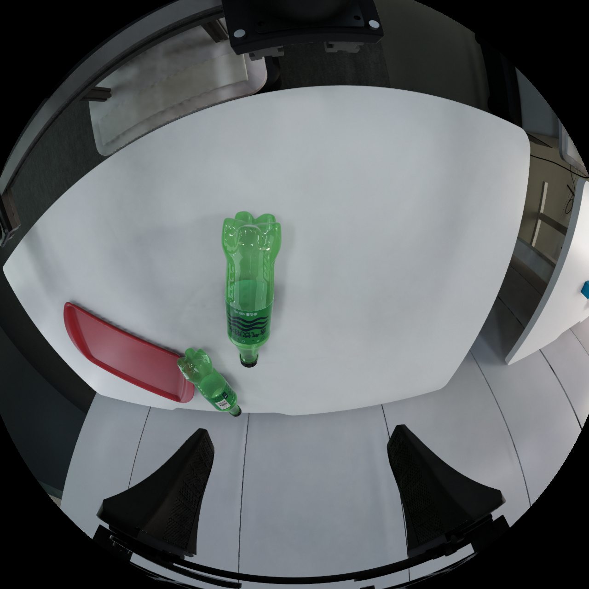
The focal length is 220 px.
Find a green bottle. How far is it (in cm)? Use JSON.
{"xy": [246, 309], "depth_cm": 24.3}
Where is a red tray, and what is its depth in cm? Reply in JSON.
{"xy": [170, 383], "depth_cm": 47.8}
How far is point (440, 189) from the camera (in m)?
0.21
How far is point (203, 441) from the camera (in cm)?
8.7
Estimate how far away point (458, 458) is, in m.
0.35
